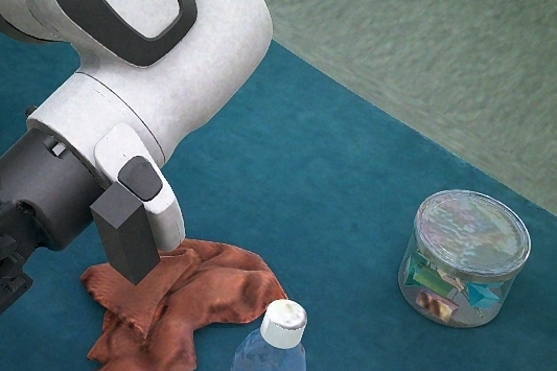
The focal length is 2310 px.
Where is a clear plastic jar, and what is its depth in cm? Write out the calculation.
Location: (454, 302)
Edge pixels: (399, 267), (499, 309)
Size in pixels = √((499 - 399)² + (309 - 267)²) = 108 px
Physical size ≈ 9.3 cm
Depth = focal length · physical size / size in pixels = 2310 · 9.3 / 108 = 198.9 cm
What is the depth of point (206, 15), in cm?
156.0
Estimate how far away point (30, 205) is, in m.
1.522
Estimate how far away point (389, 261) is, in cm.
201.7
